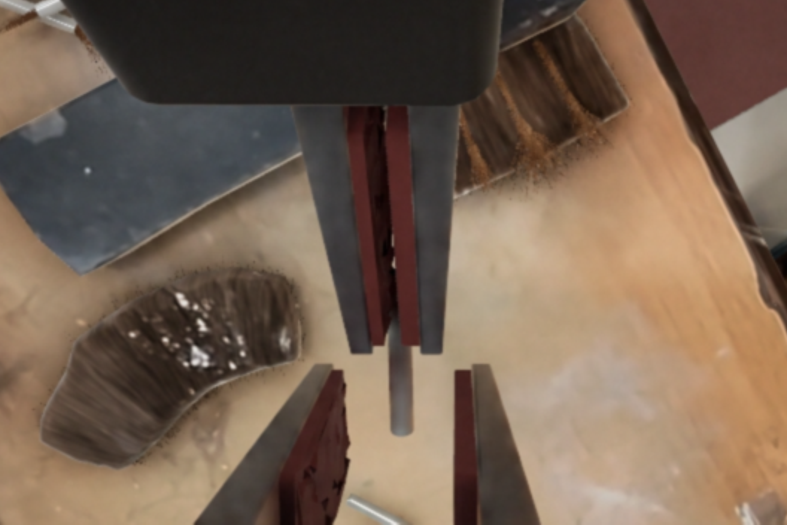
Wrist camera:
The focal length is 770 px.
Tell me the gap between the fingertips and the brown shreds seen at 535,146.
About 4.1 in from the brown shreds seen at 535,146.

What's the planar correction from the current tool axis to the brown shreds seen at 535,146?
To line the gripper up with the brown shreds seen at 535,146 in its own frame, it should move 1.3 in right and 1.8 in up.

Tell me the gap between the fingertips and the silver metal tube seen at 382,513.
About 4.7 in from the silver metal tube seen at 382,513.

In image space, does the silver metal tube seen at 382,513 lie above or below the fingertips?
In the picture, the silver metal tube seen at 382,513 is below the fingertips.

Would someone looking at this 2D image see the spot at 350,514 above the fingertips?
No.

